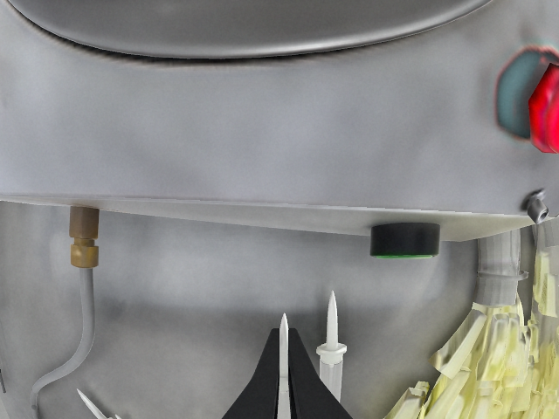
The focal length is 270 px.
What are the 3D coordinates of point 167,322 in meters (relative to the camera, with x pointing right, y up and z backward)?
(-0.061, -0.061, -0.129)

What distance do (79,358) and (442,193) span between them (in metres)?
0.173

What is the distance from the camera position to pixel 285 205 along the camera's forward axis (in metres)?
0.063

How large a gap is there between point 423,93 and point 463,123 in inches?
0.54

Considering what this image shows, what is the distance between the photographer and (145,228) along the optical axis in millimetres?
131

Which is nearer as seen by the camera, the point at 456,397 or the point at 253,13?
the point at 253,13

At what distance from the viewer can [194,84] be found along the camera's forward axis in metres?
0.044

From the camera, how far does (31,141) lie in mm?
47

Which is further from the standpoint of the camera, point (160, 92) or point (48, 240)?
point (48, 240)

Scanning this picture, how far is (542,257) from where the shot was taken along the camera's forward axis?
0.120 meters

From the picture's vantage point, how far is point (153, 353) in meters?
0.127

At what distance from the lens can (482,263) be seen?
12.6cm

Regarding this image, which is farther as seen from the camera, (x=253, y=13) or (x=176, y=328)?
(x=176, y=328)

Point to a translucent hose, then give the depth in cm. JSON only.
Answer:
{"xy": [88, 274], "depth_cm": 8.9}

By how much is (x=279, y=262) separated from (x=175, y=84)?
10.2cm

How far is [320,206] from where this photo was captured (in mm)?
63

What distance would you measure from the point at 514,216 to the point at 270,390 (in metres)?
0.099

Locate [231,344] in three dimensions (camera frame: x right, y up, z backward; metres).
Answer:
(-0.026, -0.071, -0.128)
